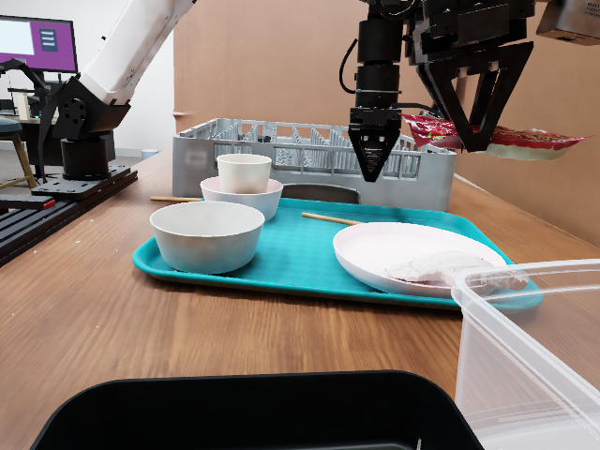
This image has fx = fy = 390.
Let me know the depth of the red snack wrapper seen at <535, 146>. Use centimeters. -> Around 29.8 cm.
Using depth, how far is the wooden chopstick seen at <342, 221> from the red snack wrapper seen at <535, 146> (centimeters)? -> Roughly 30.6 cm.
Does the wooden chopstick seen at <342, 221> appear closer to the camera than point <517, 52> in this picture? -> no
